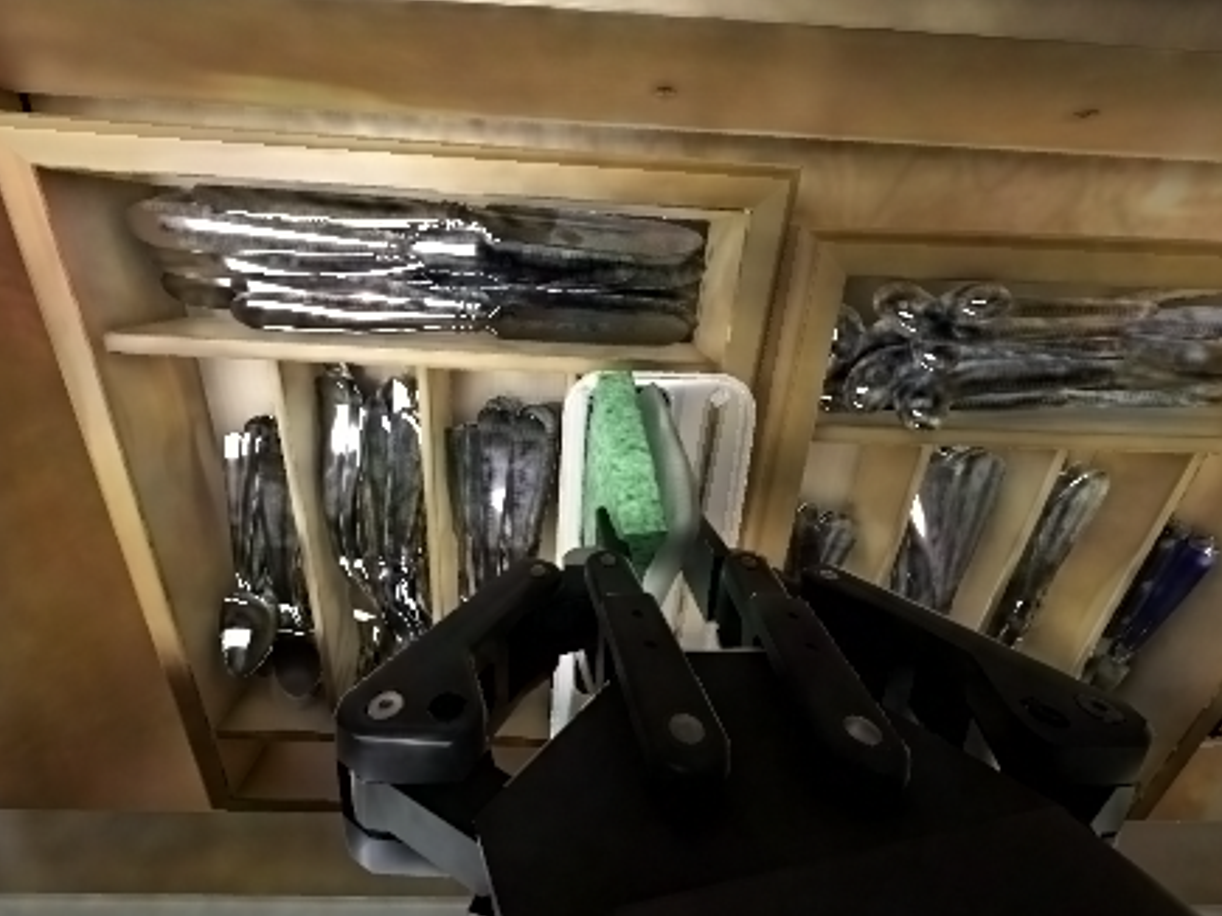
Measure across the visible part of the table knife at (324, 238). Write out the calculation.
True size ~ 22.2 cm
Edge pixels: (124, 220), (637, 268)
Size in pixels = sqrt((637 - 124)**2 + (268 - 220)**2) = 515 px
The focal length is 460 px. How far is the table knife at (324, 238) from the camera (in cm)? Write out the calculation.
Depth = focal length * true size / size in pixels = 460 * 22.2 / 515 = 19.8 cm
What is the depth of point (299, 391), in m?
0.226
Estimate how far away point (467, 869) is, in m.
0.064
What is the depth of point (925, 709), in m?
0.101
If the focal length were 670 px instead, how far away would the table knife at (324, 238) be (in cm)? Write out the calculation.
Depth = focal length * true size / size in pixels = 670 * 22.2 / 515 = 28.9 cm
